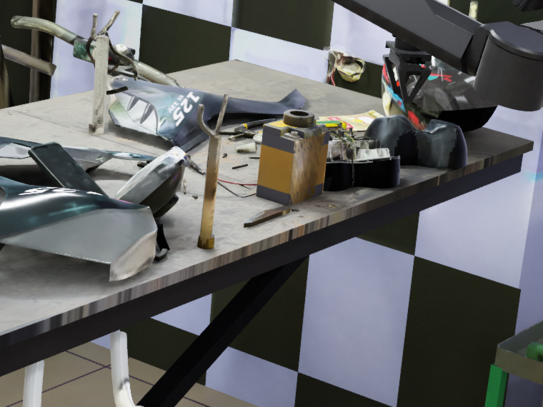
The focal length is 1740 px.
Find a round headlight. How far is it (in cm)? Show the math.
Location: (153, 186)
Endpoints: (142, 168), (176, 203)
Size in the image = sqrt((176 - 142)^2 + (203 - 168)^2) = 49 px
Actual size ≈ 7.9 cm
Depth = focal length * actual size / size in the image = 1740 * 7.9 / 49 = 280.5 cm
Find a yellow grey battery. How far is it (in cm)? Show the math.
Location: (302, 158)
Endpoints: (288, 206), (296, 127)
Size in the image = sqrt((296 - 288)^2 + (206 - 127)^2) = 79 px
Actual size ≈ 14.0 cm
Depth = focal length * actual size / size in the image = 1740 * 14.0 / 79 = 308.4 cm
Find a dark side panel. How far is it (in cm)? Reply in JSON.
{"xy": [67, 231], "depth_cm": 258.0}
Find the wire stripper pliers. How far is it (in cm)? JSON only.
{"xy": [238, 132], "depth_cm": 344.3}
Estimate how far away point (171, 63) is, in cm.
462.7
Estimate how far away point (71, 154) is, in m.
3.050
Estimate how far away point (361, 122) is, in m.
3.635
